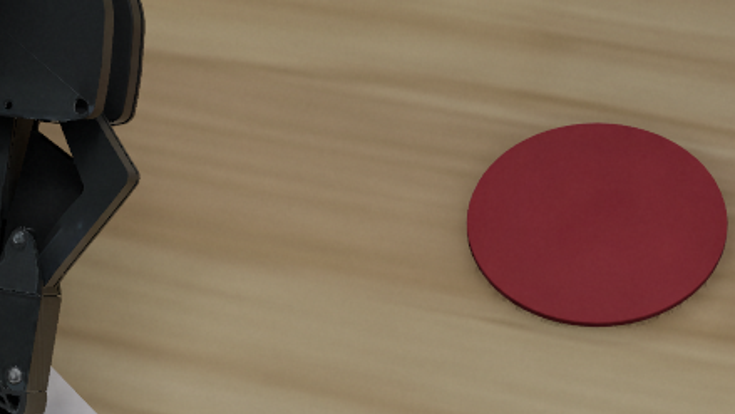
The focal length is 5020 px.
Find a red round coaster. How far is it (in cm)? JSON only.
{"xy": [551, 203], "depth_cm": 174.3}
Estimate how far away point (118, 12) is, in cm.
149.3
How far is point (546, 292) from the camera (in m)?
1.719
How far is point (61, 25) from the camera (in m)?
1.458
